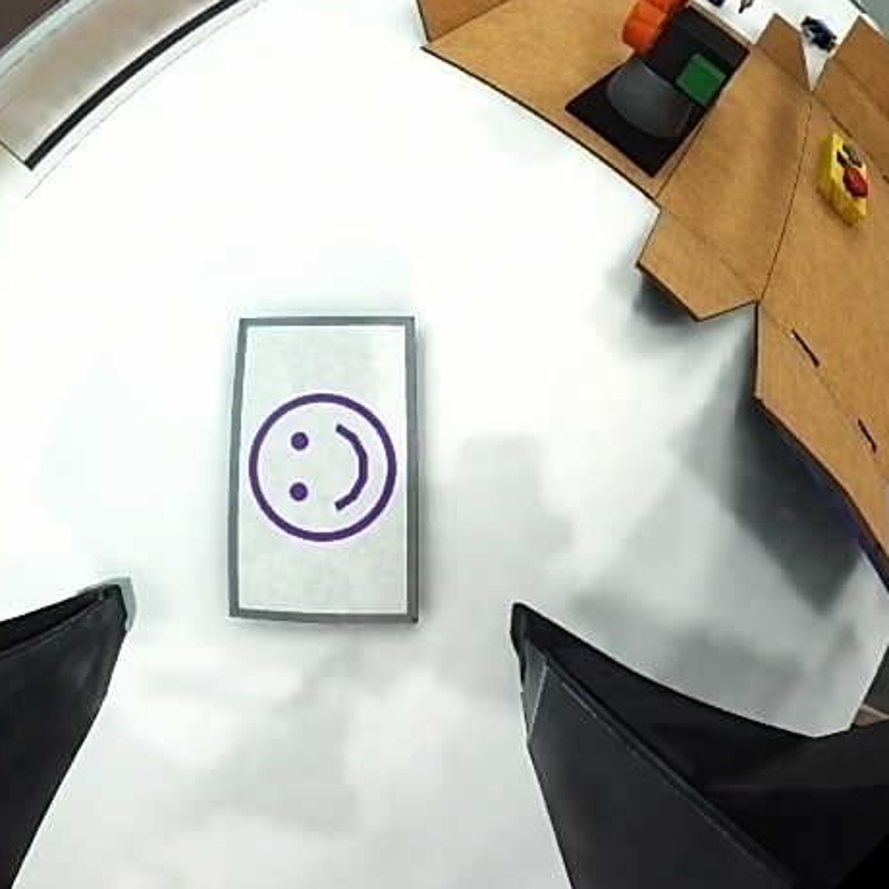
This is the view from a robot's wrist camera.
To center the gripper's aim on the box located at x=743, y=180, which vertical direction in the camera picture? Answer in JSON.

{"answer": "up"}

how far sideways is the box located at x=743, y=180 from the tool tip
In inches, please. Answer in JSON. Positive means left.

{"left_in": -8.4}

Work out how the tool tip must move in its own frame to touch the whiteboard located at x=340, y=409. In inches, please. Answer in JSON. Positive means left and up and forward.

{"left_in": -0.1, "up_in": 1.2, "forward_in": 2.8}

